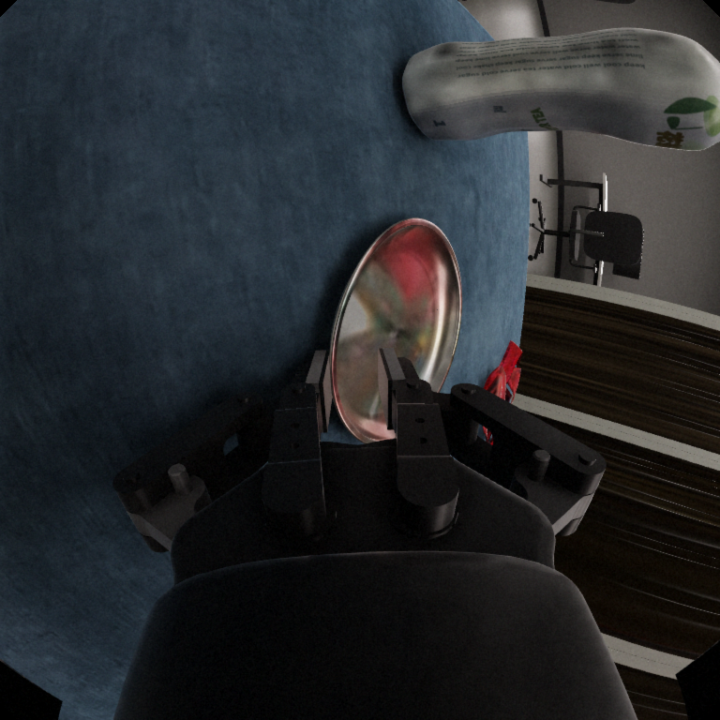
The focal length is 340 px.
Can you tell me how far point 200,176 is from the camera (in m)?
0.098

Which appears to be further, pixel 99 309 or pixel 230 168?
pixel 230 168

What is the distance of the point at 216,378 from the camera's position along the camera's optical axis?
0.124 metres

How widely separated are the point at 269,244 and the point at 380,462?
0.094 m

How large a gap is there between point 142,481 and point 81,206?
81 mm

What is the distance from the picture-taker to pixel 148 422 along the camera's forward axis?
4.14 inches

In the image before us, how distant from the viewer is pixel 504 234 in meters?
0.327

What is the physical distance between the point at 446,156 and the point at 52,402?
261mm

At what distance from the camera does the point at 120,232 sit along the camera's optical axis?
0.083 metres

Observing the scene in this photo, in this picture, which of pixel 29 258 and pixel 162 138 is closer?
pixel 29 258

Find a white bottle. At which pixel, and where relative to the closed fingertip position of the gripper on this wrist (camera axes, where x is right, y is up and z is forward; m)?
(509, 96), offset (0.077, 0.138, -0.033)

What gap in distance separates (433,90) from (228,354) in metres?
0.169

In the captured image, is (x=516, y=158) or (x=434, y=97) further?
(x=516, y=158)

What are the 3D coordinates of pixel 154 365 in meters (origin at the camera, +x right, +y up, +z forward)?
(-0.071, -0.002, 0.103)

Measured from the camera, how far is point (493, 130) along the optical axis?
0.507 ft

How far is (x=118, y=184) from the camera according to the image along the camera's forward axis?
7.7cm

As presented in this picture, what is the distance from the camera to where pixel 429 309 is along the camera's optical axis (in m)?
0.233

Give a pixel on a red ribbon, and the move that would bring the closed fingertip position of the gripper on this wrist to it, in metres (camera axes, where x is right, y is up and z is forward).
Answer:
(498, 382), offset (0.146, -0.018, 0.181)

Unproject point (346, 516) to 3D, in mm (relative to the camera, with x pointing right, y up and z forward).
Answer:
(-3, -32, 66)
